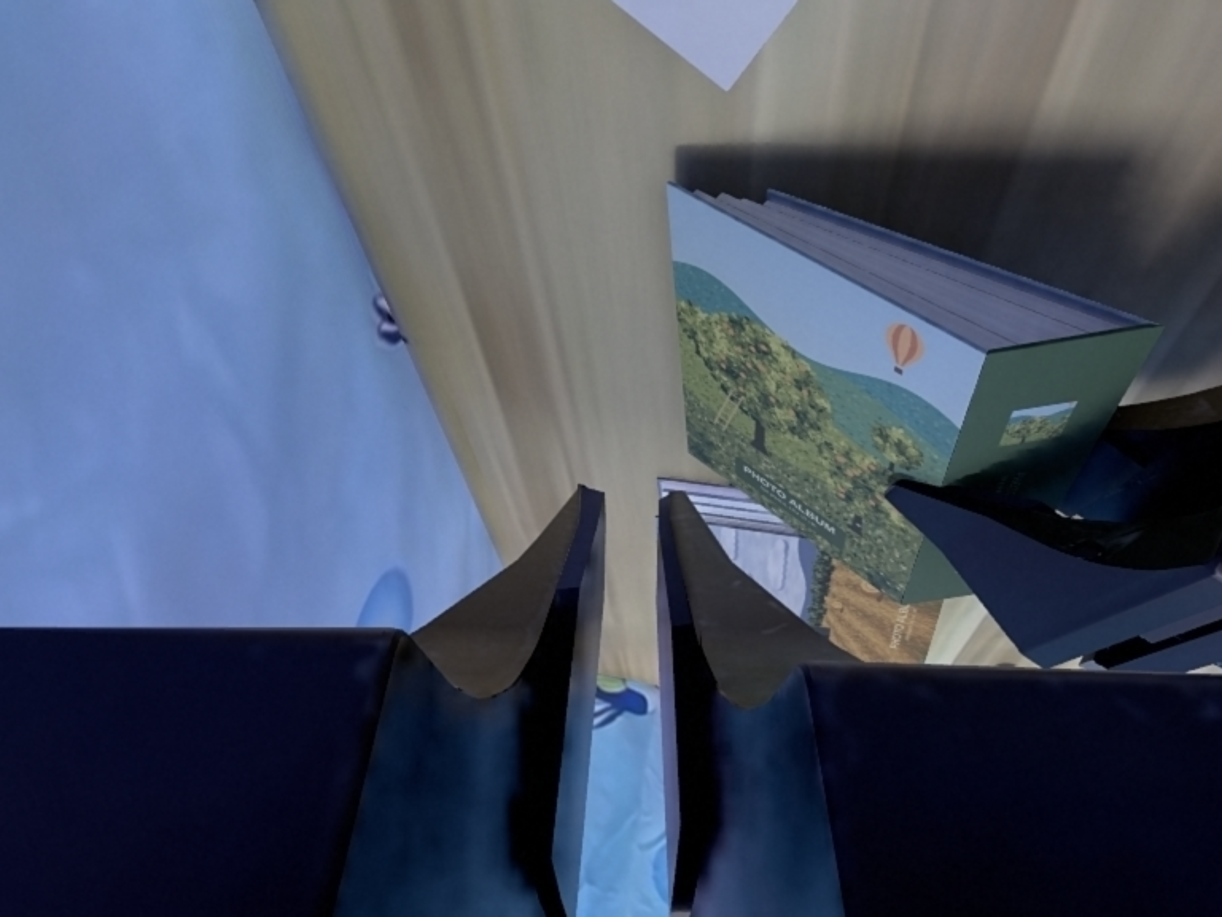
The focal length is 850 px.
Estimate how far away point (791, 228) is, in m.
0.294
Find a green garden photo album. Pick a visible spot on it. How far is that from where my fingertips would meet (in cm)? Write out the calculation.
Where the fingertips would meet: at (628, 484), depth ~ 14.4 cm
Green garden photo album: at (980, 354), depth ~ 25.1 cm
Ahead = object depth - fingertip depth = 25.1 - 14.4 = 10.7 cm
Right of the fingertips ~ 10.6 cm
Down from the fingertips ~ -3.5 cm
Straight-line distance = sqrt(ahead**2 + right**2 + down**2) = sqrt(10.7**2 + 10.6**2 + (-3.5)**2) = 15.5 cm
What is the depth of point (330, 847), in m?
0.030
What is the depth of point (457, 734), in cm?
4.8
